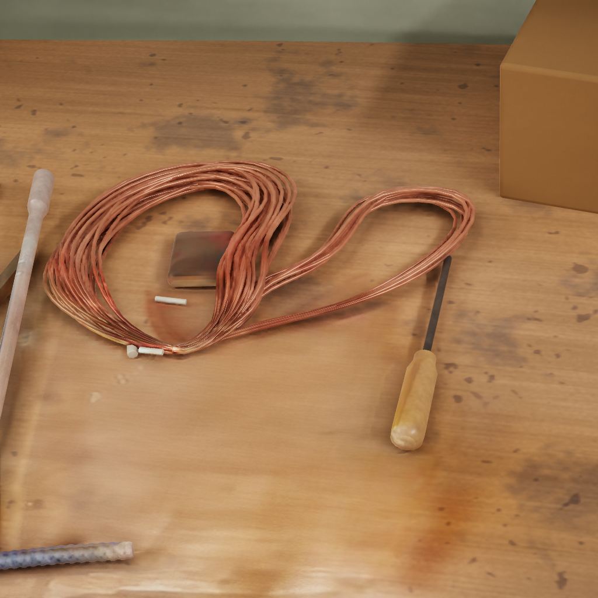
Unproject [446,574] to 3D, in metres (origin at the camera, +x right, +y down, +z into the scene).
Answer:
(0.091, 0.170, 1.095)

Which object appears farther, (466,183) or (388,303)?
(466,183)

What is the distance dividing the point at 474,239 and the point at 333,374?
18.3 centimetres

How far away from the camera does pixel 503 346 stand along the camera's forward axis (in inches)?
49.50

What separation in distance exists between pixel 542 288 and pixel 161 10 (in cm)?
53.9

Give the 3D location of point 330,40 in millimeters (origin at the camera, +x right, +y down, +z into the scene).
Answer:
(29, -239, 1639)

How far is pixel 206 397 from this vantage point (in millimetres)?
1238

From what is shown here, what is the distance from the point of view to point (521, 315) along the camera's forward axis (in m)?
1.282

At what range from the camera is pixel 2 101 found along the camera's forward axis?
1.562 meters

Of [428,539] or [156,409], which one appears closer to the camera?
[428,539]

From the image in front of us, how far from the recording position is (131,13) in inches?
65.72

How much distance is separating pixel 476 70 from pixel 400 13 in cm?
10.7

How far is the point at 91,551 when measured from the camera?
1114mm

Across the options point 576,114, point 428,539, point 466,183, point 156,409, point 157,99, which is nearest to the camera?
point 428,539

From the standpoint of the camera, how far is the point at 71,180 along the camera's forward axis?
1457 mm

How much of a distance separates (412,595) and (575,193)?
40.9 centimetres

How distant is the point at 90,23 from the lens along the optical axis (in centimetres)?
168.7
